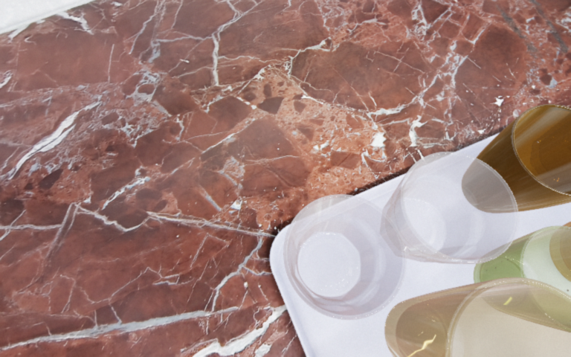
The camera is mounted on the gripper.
What depth does the camera see the clear glass at (349, 254) at? In centimeters, please.

It's about 28.7 centimetres away.

Camera distance of pixel (123, 17)? In centimeters, please.

40.8 centimetres from the camera.

Which is further off, pixel (236, 41) or pixel (116, 222)?

Pixel (236, 41) is further away.

Depth of pixel (131, 240) from the viewer? In centimeters, please.

Looks like 30.5 centimetres.

Between pixel (123, 17) and the clear glass at (349, 254), what's the distance? In centimeters, please.

Best guess: 41.7 centimetres.

Roughly how far is pixel (236, 41) from pixel (83, 14) in the actual scene? In centimeters, please.

approx 21.3 centimetres

What is the depth value of pixel (83, 14)? In centimeters, please.

I'd say 41.0 centimetres.

Can you tell how far pixel (17, 137) is from the camera? In centimeters, please.

About 34.5 centimetres from the camera.

